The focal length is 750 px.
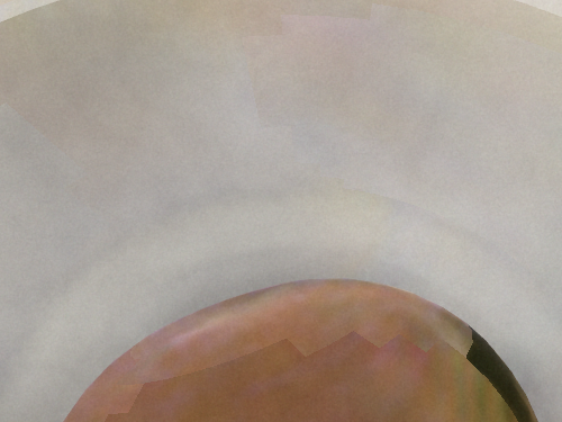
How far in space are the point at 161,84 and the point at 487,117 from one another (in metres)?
0.043

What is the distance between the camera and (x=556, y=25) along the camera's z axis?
0.268 feet

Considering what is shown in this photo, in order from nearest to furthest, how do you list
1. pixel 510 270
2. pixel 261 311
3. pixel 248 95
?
pixel 261 311, pixel 248 95, pixel 510 270

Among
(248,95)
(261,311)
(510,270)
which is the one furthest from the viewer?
(510,270)

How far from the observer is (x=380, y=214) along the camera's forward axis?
0.126 metres

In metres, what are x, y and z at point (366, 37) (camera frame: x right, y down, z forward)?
(0.011, -0.021, 0.091)

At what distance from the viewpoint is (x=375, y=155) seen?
114mm

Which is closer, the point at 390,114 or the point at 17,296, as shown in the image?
the point at 390,114

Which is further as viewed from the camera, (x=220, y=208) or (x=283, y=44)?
(x=220, y=208)

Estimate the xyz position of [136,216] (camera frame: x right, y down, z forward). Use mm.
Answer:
(-24, 1, 125)

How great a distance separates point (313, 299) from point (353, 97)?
3.3 centimetres

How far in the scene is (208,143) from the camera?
11.2 cm

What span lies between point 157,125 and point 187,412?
4.7 cm

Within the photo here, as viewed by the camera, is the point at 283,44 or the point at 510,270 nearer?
the point at 283,44

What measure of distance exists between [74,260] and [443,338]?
2.76 inches

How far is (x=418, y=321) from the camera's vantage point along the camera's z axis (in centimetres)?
8.1

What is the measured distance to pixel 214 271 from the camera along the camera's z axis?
0.435 ft

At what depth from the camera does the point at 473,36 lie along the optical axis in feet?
0.283

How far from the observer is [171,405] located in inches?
2.92

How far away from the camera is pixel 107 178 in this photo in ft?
0.375

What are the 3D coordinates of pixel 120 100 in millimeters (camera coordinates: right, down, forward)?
(-21, -15, 100)

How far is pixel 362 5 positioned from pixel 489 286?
6.1 cm

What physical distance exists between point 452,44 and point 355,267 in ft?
0.171
